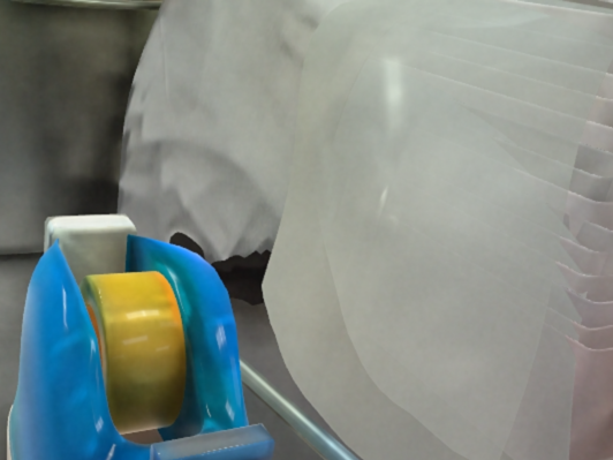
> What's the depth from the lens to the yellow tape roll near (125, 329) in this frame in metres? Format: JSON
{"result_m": 0.162}
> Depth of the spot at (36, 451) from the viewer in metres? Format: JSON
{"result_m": 0.153}
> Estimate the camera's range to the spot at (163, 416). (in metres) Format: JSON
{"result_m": 0.171}
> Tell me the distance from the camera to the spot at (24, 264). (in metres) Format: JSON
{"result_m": 0.318}
